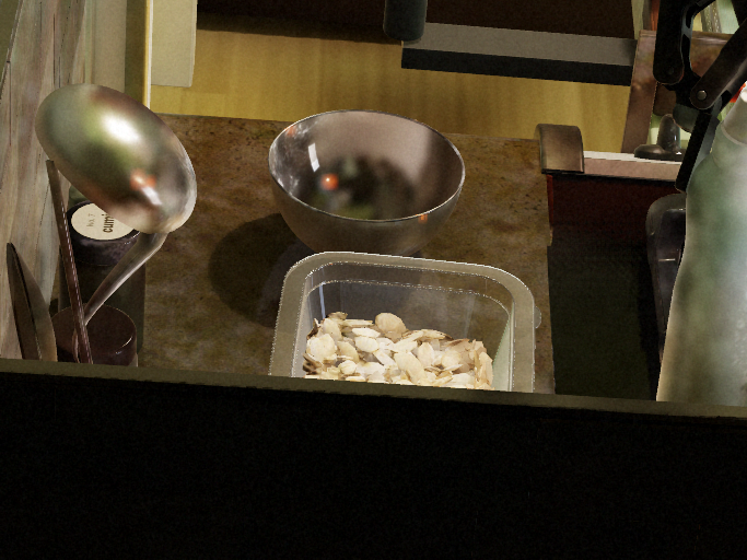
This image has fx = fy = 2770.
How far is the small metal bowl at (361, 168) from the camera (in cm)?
178.4
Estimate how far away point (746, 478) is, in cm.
118.0
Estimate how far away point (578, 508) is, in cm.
118.6
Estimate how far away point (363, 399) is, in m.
1.152
